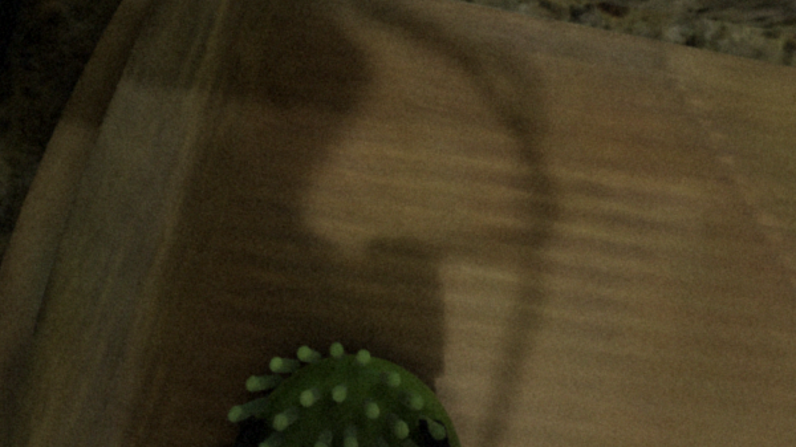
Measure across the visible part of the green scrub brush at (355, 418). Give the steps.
Real size ≈ 6.4 cm
Edges: (228, 418), (450, 418)
Apparent size = 450 - 228 = 222 px
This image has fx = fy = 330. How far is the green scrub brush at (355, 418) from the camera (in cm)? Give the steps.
Depth = focal length * real size / apparent size = 330 * 6.4 / 222 = 9.5 cm
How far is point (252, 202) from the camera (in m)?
0.122
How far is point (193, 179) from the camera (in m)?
0.123
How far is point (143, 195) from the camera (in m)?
0.122
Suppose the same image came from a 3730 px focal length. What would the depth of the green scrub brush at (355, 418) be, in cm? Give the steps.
Depth = focal length * real size / apparent size = 3730 * 6.4 / 222 = 107.5 cm
